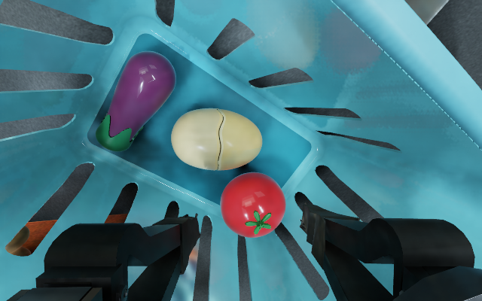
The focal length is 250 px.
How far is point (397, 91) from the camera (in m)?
0.08
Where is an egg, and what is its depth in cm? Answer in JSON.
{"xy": [202, 152], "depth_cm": 15.7}
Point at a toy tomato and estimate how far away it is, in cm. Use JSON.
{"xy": [242, 211], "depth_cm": 17.7}
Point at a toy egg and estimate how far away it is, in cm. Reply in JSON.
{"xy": [247, 140], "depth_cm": 16.2}
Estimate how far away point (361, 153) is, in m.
0.17
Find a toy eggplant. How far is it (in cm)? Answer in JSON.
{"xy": [137, 82], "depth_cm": 14.6}
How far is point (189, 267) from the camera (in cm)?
16.7
